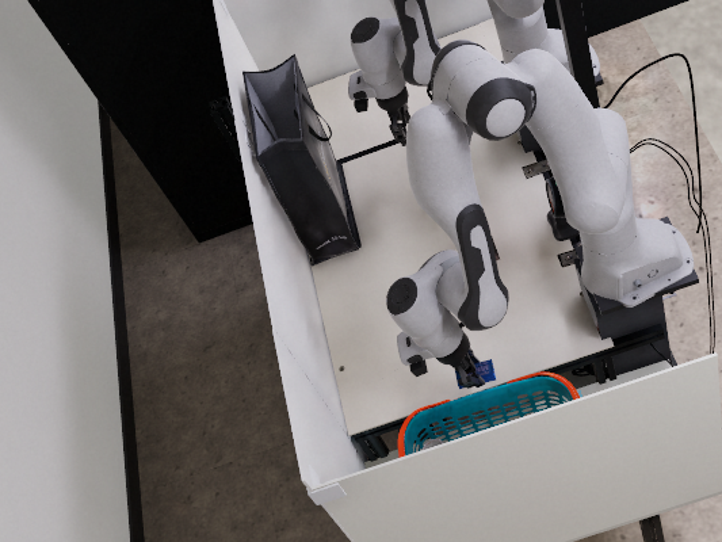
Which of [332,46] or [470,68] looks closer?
[470,68]

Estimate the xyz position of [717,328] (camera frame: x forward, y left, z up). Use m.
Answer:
(3.142, -1.021, -0.165)

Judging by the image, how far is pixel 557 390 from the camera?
7.429 feet

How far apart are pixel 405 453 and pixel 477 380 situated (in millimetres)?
233

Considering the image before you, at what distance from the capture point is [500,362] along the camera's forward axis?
236.4 cm

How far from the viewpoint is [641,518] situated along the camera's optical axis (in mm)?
2238

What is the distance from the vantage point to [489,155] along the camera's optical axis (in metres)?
2.701

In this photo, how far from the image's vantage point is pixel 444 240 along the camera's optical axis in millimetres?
2593

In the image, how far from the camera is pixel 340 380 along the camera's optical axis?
246.0 cm

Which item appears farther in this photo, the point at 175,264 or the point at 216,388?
the point at 175,264

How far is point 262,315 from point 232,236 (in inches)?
15.03

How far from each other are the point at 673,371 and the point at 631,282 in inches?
15.96

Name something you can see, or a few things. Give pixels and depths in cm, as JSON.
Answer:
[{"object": "dark bag", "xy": [282, 133], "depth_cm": 270.0}, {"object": "teal basket", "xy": [440, 412], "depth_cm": 228.5}]

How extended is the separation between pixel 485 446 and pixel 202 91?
186.0 centimetres

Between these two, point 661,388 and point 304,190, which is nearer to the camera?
point 661,388

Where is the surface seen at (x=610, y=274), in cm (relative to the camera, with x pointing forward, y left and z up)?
(216.1, -49.1, -0.7)

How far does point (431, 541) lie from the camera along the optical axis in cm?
212.1

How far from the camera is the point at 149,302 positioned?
12.591ft
